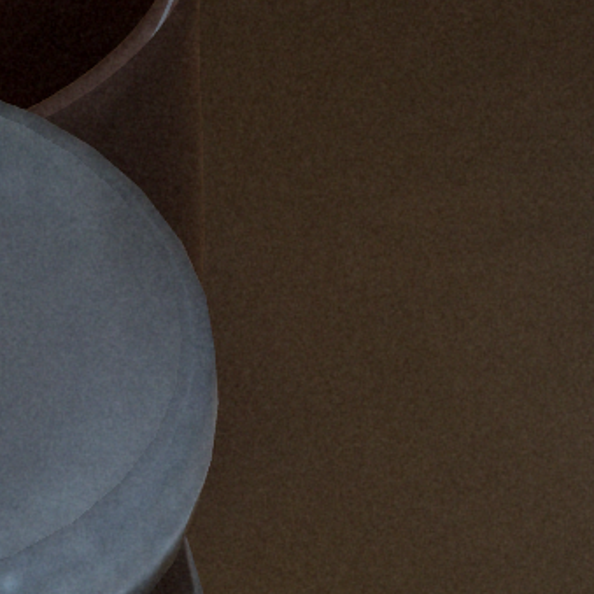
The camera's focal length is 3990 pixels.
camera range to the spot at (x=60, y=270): 43.8 centimetres
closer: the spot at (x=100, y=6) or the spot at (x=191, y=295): The spot at (x=191, y=295)
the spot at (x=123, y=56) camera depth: 48.9 centimetres
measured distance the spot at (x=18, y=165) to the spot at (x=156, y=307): 2.7 centimetres
